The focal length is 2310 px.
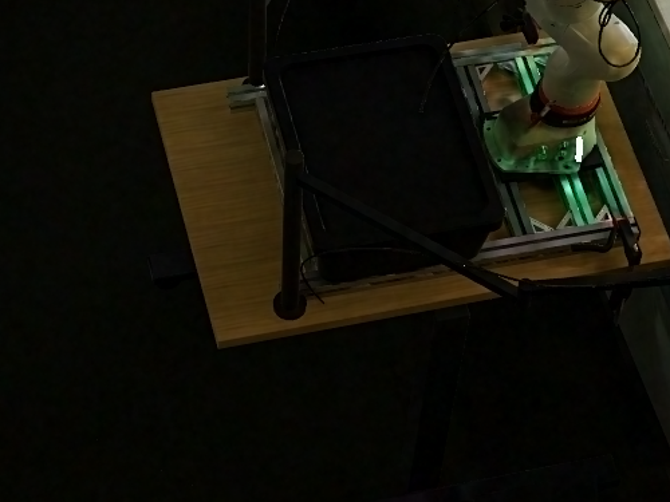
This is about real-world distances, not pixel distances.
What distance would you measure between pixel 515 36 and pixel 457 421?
0.916 m

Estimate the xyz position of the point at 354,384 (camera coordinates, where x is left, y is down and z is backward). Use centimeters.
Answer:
(-4.4, 30.3, -522.6)

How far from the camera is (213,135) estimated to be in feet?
15.122

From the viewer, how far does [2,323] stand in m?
5.290

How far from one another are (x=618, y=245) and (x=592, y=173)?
173mm

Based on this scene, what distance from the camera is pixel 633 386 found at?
5248mm

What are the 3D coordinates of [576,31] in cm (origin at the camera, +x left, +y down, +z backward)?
(-44.7, -40.6, -426.7)

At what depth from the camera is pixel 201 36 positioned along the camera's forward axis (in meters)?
5.798

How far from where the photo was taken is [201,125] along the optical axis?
462.3 cm

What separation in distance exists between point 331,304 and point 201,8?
166.0 cm

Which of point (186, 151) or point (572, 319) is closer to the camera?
point (186, 151)

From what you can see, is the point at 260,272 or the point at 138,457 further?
the point at 138,457

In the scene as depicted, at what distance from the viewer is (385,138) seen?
4.401m

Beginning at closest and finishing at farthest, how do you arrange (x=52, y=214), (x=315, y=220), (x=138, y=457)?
1. (x=315, y=220)
2. (x=138, y=457)
3. (x=52, y=214)

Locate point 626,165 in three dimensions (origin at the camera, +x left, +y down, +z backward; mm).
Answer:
(-583, -172, -4623)

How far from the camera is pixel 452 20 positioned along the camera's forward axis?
585.4cm

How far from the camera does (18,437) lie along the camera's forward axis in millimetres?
5120

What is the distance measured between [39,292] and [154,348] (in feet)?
1.020

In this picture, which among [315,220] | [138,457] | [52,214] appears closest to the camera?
[315,220]

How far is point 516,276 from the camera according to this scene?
4.452m

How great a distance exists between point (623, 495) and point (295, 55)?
1306mm

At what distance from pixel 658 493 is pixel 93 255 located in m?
1.420

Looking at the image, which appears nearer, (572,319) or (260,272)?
(260,272)
